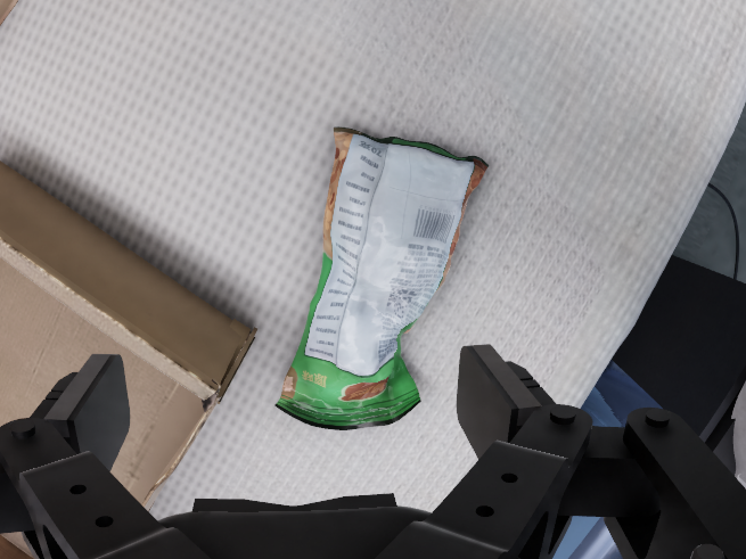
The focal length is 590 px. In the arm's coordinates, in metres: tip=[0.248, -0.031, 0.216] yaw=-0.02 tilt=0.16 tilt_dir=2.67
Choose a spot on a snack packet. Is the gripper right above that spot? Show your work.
Snack packet: at (382, 232)
Going straight down, the gripper lands at: (341, 242)
Offset right in the picture ≈ 0.026 m
Offset up in the picture ≈ 0.008 m
Picture right, in the arm's axes = (cos(yaw), sin(yaw)) = (cos(-0.02), sin(-0.02)) = (1.000, -0.020)
Picture up, in the arm's axes = (-sin(yaw), cos(yaw)) = (0.020, 1.000)
Move = offset right × picture right + offset up × picture up = 0.026 × (1.000, -0.020) + 0.008 × (0.020, 1.000) = (0.026, 0.007) m
New position = tip + move = (0.248, -0.031) + (0.026, 0.007) = (0.274, -0.024) m
Length of the move = √(0.026² + 0.007²) = 0.027 m
Lined up (within 0.02 m)? 0.027 ≥ 0.02, so no
